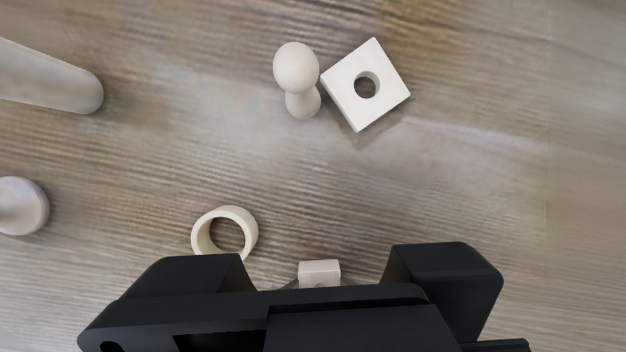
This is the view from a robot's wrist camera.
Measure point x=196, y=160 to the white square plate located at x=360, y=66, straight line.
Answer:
13.0 cm
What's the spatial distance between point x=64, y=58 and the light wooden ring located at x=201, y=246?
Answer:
15.2 cm
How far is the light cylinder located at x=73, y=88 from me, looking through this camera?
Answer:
12.6 cm
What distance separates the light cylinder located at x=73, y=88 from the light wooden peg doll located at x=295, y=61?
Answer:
14.1 cm
